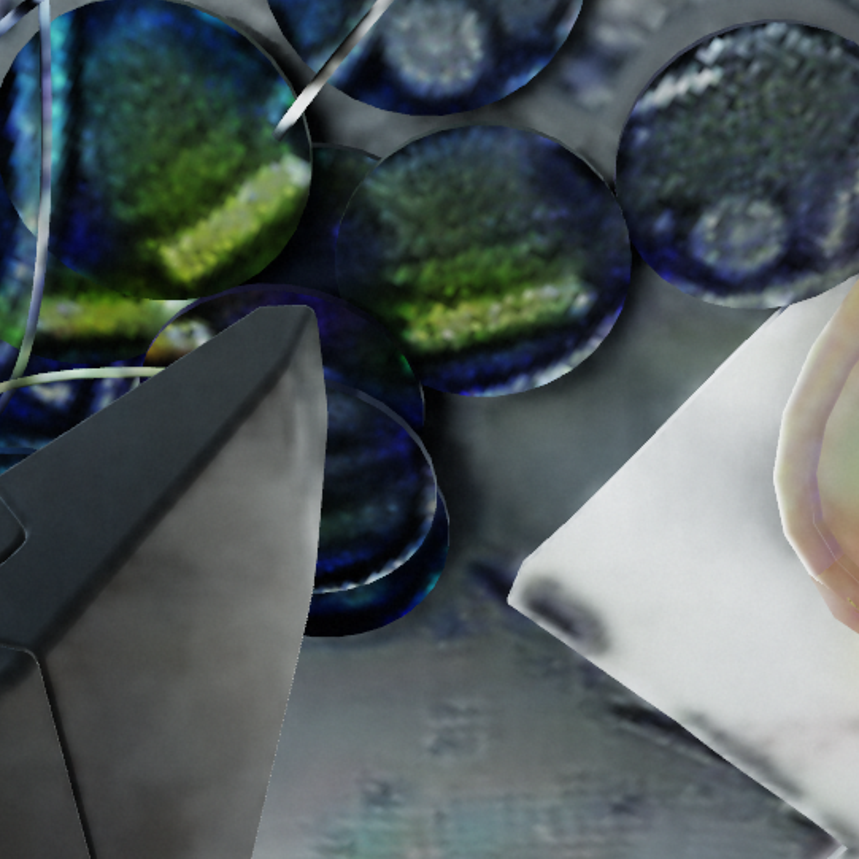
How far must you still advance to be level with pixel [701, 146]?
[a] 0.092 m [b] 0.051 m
b
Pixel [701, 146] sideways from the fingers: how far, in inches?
right: 0.5 in
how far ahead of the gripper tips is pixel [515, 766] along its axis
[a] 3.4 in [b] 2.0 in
b
